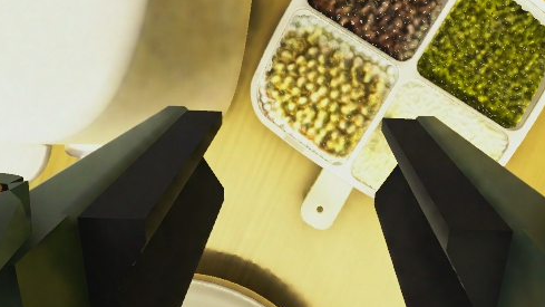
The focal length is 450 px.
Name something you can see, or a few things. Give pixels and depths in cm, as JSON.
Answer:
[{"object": "white divided dish", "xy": [330, 185], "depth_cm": 27.7}]

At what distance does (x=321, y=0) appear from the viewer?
0.272m

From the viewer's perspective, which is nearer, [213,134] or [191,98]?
[213,134]

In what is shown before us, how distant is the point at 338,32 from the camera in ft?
0.900

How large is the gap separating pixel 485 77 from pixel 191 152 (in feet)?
0.808

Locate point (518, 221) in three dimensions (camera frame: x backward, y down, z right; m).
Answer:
(-0.050, 0.008, 0.029)

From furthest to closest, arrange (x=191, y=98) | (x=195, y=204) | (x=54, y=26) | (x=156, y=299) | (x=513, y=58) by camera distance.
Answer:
(x=513, y=58)
(x=191, y=98)
(x=54, y=26)
(x=195, y=204)
(x=156, y=299)

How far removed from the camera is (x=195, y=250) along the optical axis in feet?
0.261

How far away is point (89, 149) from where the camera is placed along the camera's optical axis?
0.806 feet

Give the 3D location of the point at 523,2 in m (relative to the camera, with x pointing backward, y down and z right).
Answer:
(-0.260, -0.092, 0.153)

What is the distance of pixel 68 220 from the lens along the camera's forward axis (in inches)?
2.01

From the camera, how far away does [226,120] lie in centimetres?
29.9

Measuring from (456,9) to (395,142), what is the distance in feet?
0.733

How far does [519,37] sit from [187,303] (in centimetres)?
27.1

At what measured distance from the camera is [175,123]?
8.9 centimetres

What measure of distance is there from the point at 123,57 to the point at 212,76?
0.286 ft

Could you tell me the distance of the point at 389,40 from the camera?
0.268 m

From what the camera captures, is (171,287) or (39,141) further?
(39,141)
